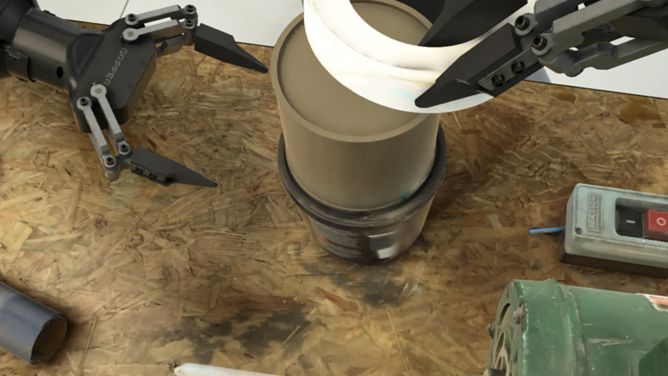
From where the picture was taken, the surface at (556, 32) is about twenty-six centimetres away.
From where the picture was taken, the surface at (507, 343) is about forty-four centimetres away.
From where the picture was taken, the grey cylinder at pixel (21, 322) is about fifty-three centimetres away.
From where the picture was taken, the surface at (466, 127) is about sixty-four centimetres away.
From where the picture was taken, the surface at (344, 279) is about fifty-eight centimetres away.
